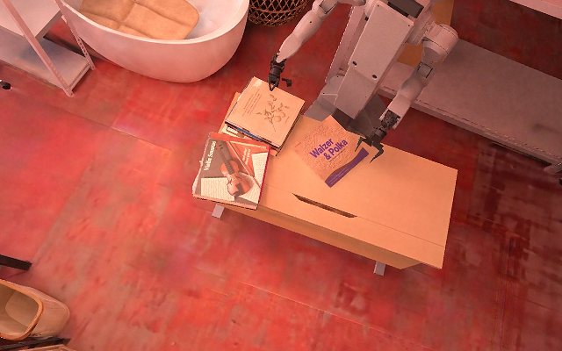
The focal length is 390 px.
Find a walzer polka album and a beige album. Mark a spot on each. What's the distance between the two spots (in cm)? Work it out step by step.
Walzer polka album: at (328, 139), depth ~ 213.3 cm
Beige album: at (261, 104), depth ~ 208.1 cm
Gap in the image plane ~ 41.3 cm
Depth gap = 213.3 - 208.1 = 5.2 cm
Distance = sqrt(gap in the image plane**2 + depth gap**2) = sqrt(41.3**2 + 5.2**2) = 41.6 cm
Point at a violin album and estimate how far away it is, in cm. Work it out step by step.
Pixel: (234, 168)
Edges: (200, 165), (262, 178)
Apparent size = sqrt((262 - 200)**2 + (178 - 165)**2) = 63 px
Real size ~ 31.6 cm
Distance = focal length * real size / apparent size = 390 * 31.6 / 63 = 195.6 cm
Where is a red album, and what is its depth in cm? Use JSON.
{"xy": [263, 145], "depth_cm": 201.0}
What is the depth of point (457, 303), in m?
2.666
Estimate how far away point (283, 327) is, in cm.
246.9
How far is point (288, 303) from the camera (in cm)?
252.6
